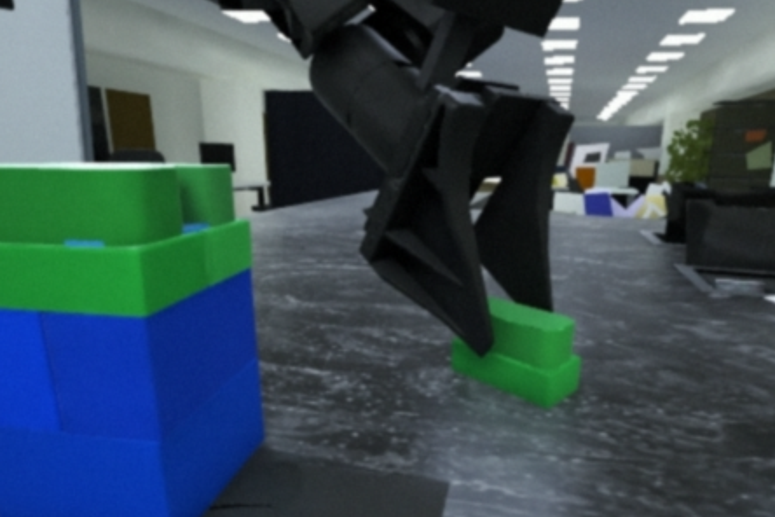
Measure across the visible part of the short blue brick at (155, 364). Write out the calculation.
Physical span ~ 6.7 cm
Opposite edges: (56, 386), (256, 343)
Span in pixels = sqrt((256 - 56)**2 + (386 - 343)**2) = 205 px
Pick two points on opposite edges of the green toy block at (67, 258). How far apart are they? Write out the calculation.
Physical span ~ 4.0 cm
Opposite edges: (66, 312), (70, 164)
Span in pixels = sqrt((70 - 66)**2 + (312 - 164)**2) = 148 px
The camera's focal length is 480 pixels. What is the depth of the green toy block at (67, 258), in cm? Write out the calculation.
Depth = focal length * physical span / span in pixels = 480 * 4.0 / 148 = 13.0 cm
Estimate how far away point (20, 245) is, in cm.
13.0
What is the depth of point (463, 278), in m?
0.240
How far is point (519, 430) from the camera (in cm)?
21.8
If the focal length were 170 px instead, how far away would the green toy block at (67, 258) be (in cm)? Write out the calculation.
Depth = focal length * physical span / span in pixels = 170 * 4.0 / 148 = 4.6 cm
